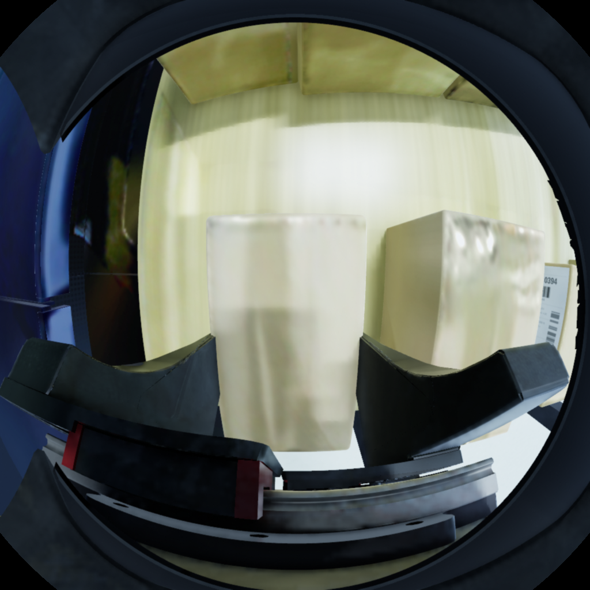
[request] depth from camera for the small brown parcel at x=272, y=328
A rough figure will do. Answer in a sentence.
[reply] In camera coordinates, the small brown parcel at x=272, y=328 has a depth of 12 cm.
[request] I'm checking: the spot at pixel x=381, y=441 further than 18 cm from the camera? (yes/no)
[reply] No.
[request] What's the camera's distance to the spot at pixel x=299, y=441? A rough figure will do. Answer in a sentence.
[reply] In camera coordinates, the spot at pixel x=299, y=441 has a depth of 14 cm.
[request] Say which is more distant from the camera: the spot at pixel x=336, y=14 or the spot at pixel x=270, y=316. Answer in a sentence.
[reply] Depth comparison of the spot at pixel x=336, y=14 and the spot at pixel x=270, y=316: the farther is the spot at pixel x=270, y=316.
